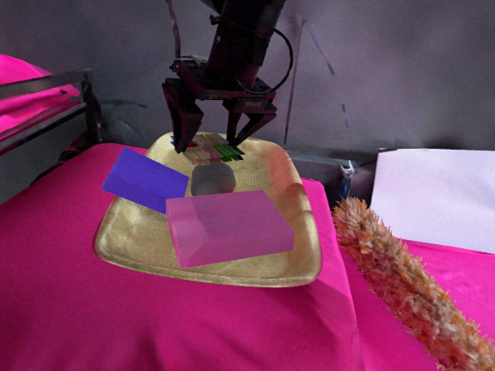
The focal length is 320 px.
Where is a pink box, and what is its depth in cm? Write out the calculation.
Position in the image: (201, 227)
Edges: (170, 234), (282, 215)
Size in pixels = √((282 - 170)² + (234 - 215)²) = 114 px
Real size ≈ 12.5 cm
Depth = focal length × real size / size in pixels = 320 × 12.5 / 114 = 35.1 cm
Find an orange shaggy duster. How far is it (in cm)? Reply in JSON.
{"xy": [419, 297], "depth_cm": 40.1}
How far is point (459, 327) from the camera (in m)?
0.365
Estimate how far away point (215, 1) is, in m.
0.342
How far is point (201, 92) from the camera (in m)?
0.318
